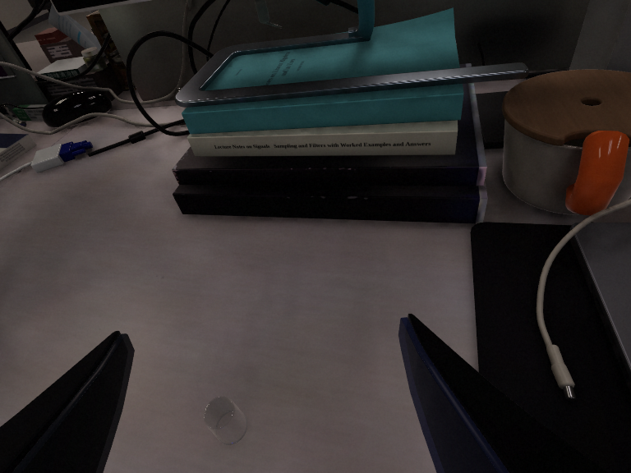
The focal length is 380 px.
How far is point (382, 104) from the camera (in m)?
0.318
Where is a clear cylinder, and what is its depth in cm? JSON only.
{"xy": [229, 420], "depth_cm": 21.7}
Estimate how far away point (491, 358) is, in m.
0.238
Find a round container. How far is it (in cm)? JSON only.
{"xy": [564, 176], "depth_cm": 28.5}
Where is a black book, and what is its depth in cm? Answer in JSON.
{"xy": [472, 156], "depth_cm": 31.5}
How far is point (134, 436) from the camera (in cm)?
24.7
